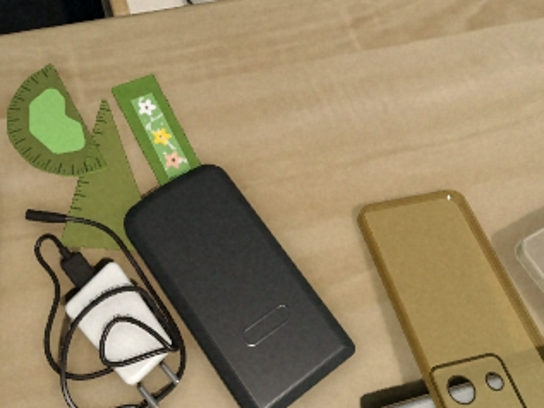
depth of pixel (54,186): 37 centimetres
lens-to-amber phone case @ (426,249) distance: 40 centimetres
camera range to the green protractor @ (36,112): 38 centimetres
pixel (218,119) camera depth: 41 centimetres
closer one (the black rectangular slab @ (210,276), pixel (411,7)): the black rectangular slab @ (210,276)
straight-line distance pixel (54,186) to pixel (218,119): 13 centimetres
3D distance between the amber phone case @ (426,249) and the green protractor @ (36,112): 29 centimetres
